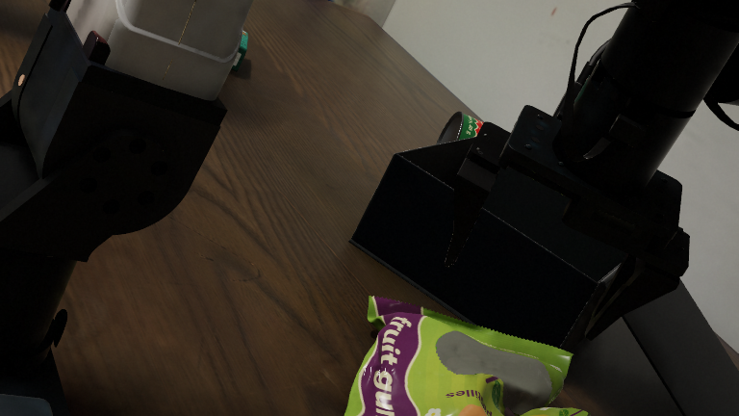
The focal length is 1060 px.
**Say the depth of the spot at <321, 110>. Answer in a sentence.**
In camera coordinates, the spot at <321, 110> has a depth of 43.2 inches.

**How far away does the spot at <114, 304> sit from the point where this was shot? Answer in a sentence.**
In this image, the depth of the spot at <114, 304> is roughly 22.7 inches.

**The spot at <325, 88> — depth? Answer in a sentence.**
Judging by eye, the spot at <325, 88> is 46.5 inches from the camera.

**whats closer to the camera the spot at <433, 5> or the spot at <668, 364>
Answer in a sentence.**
Comparing the spot at <433, 5> with the spot at <668, 364>, the nearer to the camera is the spot at <668, 364>.

